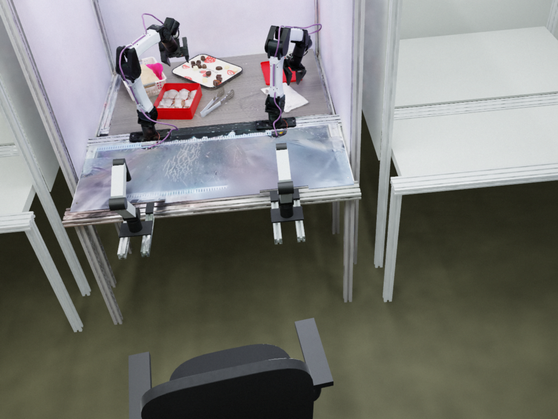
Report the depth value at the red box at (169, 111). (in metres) 2.94
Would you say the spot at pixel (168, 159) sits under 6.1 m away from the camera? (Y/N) Y.
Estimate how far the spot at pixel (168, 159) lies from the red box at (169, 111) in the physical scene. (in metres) 0.34
